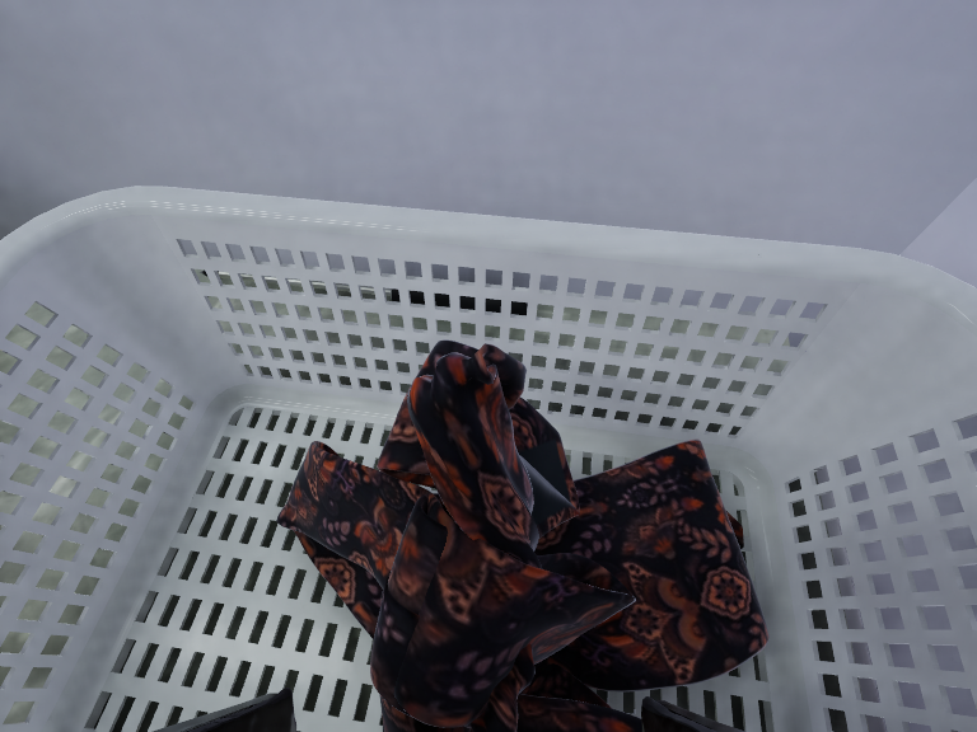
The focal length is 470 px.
(1) Compute the distance along the gripper's forward axis from the finger tips to the white plastic basket at x=113, y=276. Give it in centimetres.
Solution: 11.3
(2) Tell me how far the end effector's fingertips are from the point at x=541, y=325. Give it in centimetres.
Solution: 12.7
(3) Left or right of the claw is the point at x=68, y=576?
Solution: left
